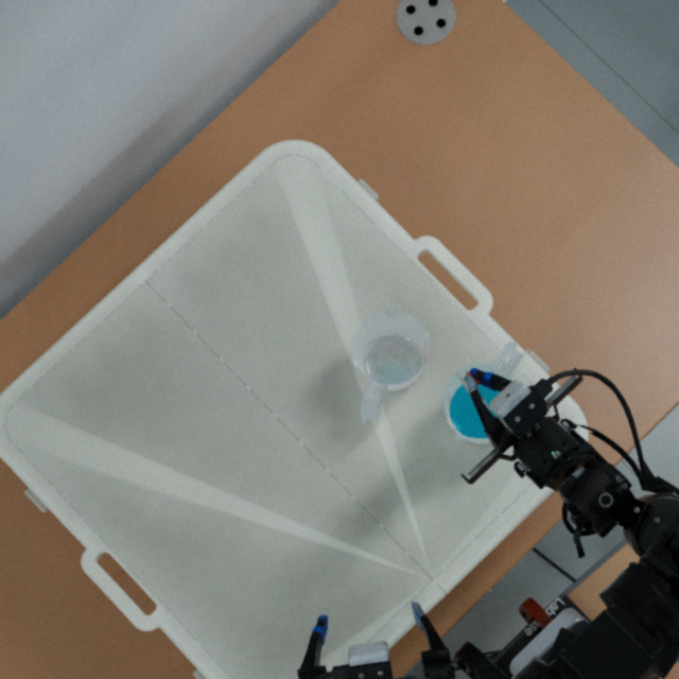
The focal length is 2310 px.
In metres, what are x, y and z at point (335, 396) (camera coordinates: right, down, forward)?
(-0.004, 0.068, 2.780)

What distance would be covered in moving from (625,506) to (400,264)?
560mm

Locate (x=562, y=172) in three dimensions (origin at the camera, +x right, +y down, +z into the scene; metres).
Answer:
(0.295, -0.221, 3.057)

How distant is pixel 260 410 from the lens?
9.126 feet

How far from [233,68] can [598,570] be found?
0.81 m

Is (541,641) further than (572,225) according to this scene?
No

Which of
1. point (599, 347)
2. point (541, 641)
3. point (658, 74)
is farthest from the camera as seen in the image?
point (658, 74)

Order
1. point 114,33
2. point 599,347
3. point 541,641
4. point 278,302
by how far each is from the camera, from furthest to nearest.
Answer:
point 599,347 > point 278,302 > point 114,33 > point 541,641

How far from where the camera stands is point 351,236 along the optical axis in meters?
2.82

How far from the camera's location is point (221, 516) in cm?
275.7

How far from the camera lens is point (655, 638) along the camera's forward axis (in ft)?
7.12

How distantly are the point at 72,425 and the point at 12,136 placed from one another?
37.2cm

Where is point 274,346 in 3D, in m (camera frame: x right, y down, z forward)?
(-0.079, 0.008, 2.796)

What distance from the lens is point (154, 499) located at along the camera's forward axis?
2764 mm

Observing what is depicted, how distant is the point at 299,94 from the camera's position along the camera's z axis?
3093mm

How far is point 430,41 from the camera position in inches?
121.92

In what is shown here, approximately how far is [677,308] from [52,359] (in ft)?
2.69

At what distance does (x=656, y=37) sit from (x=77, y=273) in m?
1.27

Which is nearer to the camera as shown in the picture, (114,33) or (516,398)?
(516,398)

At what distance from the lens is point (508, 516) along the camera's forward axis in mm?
2743

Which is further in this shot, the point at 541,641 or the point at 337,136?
the point at 337,136

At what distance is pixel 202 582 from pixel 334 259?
1.389ft

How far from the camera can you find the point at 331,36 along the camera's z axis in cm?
310.8
